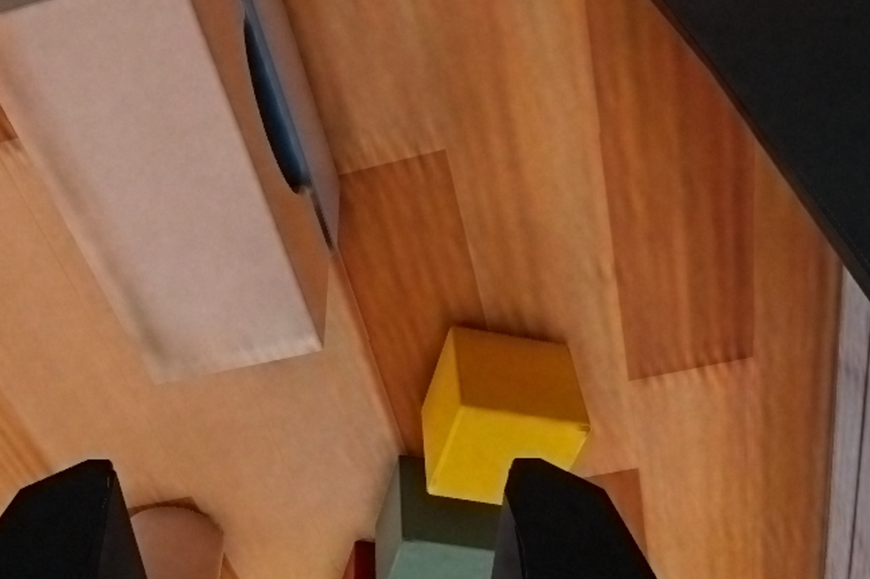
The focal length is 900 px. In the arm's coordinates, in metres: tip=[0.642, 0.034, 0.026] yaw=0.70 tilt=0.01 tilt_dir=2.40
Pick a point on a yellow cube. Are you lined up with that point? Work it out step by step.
Yellow cube: pixel (490, 415)
Going straight down, the gripper lands at: (331, 250)
Offset right in the image ≈ 0.033 m
Offset up in the image ≈ -0.042 m
Image right, in the arm's axes = (cos(yaw), sin(yaw)) = (cos(0.70), sin(0.70)) = (0.765, 0.644)
Image up, in the arm's axes = (-sin(yaw), cos(yaw)) = (-0.644, 0.765)
Move = offset right × image right + offset up × image up = 0.033 × (0.765, 0.644) + (-0.042) × (-0.644, 0.765) = (0.052, -0.011) m
Target = tip + move = (0.642, 0.034) + (0.052, -0.011) = (0.694, 0.023) m
Distance to move = √(0.052² + (-0.011)²) = 0.053 m
Lined up (within 0.02 m)? 0.053 ≥ 0.02, so no
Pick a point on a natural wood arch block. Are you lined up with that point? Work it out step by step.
Natural wood arch block: pixel (153, 156)
Going straight down, the gripper lands at: (331, 250)
Offset right in the image ≈ -0.022 m
Offset up in the image ≈ 0.033 m
Image right, in the arm's axes = (cos(yaw), sin(yaw)) = (cos(0.70), sin(0.70)) = (0.765, 0.644)
Image up, in the arm's axes = (-sin(yaw), cos(yaw)) = (-0.644, 0.765)
Move = offset right × image right + offset up × image up = -0.022 × (0.765, 0.644) + 0.033 × (-0.644, 0.765) = (-0.038, 0.011) m
Target = tip + move = (0.642, 0.034) + (-0.038, 0.011) = (0.604, 0.045) m
Distance to move = √((-0.038)² + 0.011²) = 0.040 m
Lined up (within 0.02 m)? 0.040 ≥ 0.02, so no
